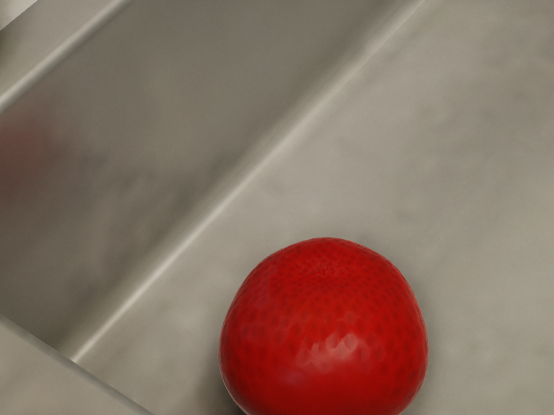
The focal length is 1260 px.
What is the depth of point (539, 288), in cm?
28.3
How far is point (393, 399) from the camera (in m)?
0.243
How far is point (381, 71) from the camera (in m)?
0.327
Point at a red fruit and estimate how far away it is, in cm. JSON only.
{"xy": [309, 349], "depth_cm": 23.8}
